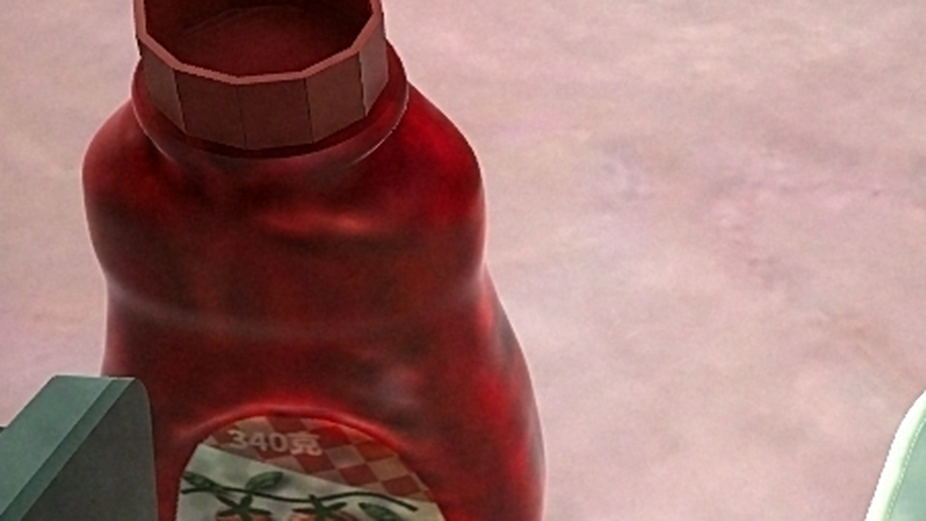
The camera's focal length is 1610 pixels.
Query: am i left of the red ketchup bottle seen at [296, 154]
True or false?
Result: false
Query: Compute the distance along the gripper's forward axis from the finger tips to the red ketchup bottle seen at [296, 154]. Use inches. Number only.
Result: 3.1
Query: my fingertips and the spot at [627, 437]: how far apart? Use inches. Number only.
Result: 8.9
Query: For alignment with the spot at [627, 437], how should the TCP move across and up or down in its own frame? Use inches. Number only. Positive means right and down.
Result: (-0.2, 3.5)
